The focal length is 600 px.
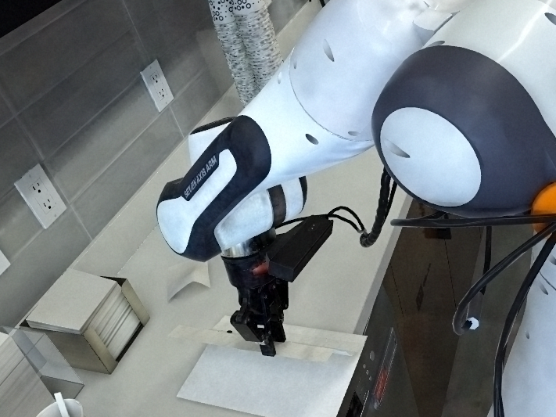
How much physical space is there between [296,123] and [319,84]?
0.173 ft

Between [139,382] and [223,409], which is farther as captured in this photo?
[139,382]

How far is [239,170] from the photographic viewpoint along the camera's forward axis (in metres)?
0.537

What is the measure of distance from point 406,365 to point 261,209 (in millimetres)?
777

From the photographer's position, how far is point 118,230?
1367 millimetres

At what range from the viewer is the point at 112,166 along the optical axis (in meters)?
1.363

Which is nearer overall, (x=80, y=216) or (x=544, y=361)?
(x=544, y=361)

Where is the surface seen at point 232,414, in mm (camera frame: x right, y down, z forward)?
(-73, 331, 963)

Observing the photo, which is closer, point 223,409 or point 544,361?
point 544,361

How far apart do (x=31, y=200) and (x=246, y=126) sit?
0.787m

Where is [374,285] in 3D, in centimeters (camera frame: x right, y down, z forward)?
(18.0, 14.5, 111.4)

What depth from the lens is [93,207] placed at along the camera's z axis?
4.316 feet

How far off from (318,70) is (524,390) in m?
0.304

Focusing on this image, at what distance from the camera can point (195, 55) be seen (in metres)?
1.625

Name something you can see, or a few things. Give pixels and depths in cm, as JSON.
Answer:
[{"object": "folded white paper", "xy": [306, 373], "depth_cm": 98.0}, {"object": "small off-white square sheet", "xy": [195, 273], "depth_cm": 124.0}, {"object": "napkin holder", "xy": [71, 348], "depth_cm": 110.8}]

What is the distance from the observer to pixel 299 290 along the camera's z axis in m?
1.147

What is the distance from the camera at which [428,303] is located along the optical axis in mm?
1535

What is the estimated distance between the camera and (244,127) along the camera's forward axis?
52.2 centimetres
